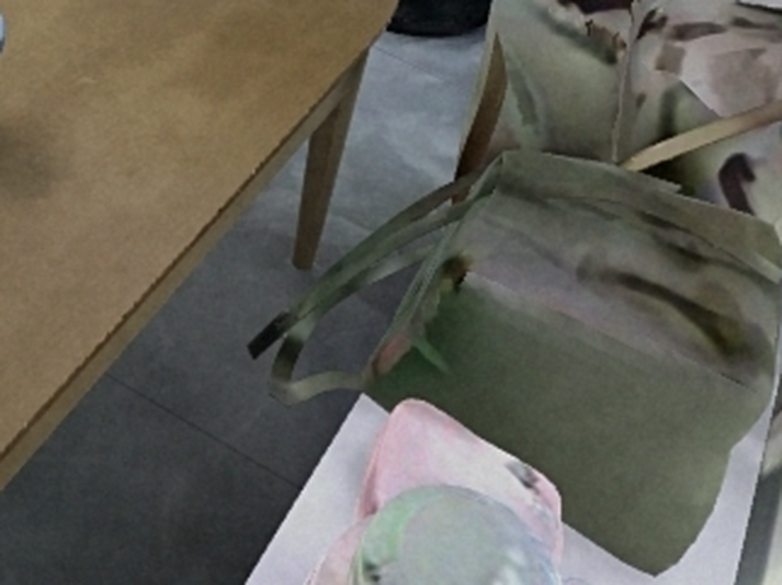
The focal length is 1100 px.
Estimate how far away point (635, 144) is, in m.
0.790
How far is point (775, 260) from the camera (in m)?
0.645
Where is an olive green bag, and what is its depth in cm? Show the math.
Position in the image: (664, 338)
Endpoints: (364, 238), (757, 421)
Size in the image = √((757 - 364)² + (421 - 238)²) = 434 px
Real size ≈ 26.1 cm
Distance from the camera = focal length · real size / size in the image = 1100 · 26.1 / 434 = 66.2 cm
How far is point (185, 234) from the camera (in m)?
0.771
